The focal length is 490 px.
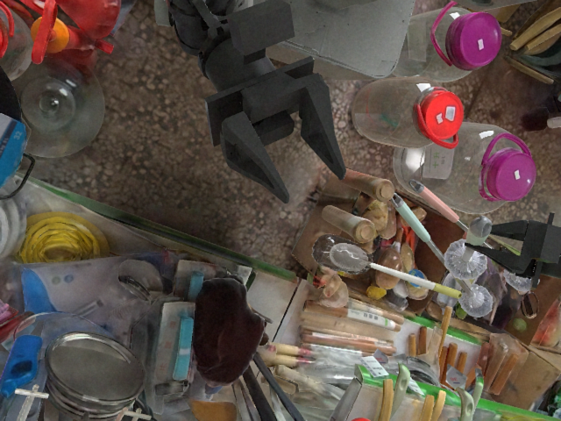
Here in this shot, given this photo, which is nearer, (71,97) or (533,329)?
(71,97)

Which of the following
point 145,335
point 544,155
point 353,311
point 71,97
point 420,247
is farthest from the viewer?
point 544,155

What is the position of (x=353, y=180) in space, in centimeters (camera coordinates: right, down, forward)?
(17.6, -7.3, 118.1)

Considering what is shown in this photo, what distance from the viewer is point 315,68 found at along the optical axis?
1174 millimetres

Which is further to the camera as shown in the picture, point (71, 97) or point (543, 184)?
point (543, 184)

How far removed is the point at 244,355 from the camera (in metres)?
0.999

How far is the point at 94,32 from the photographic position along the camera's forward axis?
97.4 centimetres

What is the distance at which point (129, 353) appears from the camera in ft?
2.660

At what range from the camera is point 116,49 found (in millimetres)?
1117

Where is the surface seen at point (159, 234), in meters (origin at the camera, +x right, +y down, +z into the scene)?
(-0.264, 0.053, 1.079)

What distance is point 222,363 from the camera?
965 millimetres

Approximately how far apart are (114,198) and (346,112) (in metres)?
0.651

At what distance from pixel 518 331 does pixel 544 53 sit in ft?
2.749

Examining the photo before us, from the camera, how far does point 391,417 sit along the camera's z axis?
921 mm

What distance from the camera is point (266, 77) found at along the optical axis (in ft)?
1.366

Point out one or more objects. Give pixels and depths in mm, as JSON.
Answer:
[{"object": "dark brown brush", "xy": [222, 298], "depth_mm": 972}, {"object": "wooden rolling pin", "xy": [313, 308], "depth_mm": 1222}, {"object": "red lid clear jar", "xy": [382, 115], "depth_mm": 1203}, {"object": "white handled brush", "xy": [328, 248], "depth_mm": 1066}, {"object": "green handled brush", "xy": [469, 267], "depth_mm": 1043}]

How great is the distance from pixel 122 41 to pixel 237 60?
800mm

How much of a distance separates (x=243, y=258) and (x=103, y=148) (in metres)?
0.417
